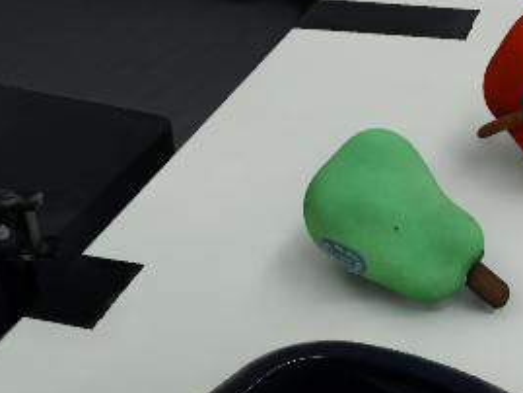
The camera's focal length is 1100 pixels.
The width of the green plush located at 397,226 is 5.0 centimetres.
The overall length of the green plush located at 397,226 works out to 7.8 centimetres.
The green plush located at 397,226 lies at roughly 45.5 centimetres from the camera.
